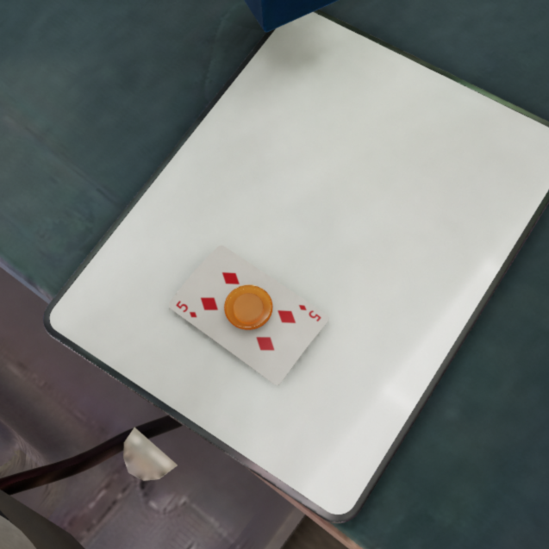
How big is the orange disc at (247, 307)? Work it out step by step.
Actual size ≈ 3.0 cm
Opposite edges: (231, 323), (265, 290)
Size in the image = √((265 − 231)² + (323 − 290)²) = 47 px
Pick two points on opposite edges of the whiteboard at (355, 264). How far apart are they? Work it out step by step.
Actual size ≈ 23.1 cm
Opposite edges: (175, 145), (465, 338)
Size in the image = √((465 − 175)² + (338 − 145)²) = 348 px
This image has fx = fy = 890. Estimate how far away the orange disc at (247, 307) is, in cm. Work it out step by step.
Depth = focal length × actual size ÷ size in the image = 890 × 3.0 ÷ 47 = 56.8 cm
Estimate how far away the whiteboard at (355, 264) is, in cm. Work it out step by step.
Depth = focal length × actual size ÷ size in the image = 890 × 23.1 ÷ 348 = 59.1 cm
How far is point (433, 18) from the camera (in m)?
0.65
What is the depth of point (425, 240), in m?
0.57
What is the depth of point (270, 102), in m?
0.63
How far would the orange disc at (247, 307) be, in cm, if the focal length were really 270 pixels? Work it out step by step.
Depth = focal length × actual size ÷ size in the image = 270 × 3.0 ÷ 47 = 17.2 cm
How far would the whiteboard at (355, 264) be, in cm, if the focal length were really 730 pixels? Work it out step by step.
Depth = focal length × actual size ÷ size in the image = 730 × 23.1 ÷ 348 = 48.5 cm
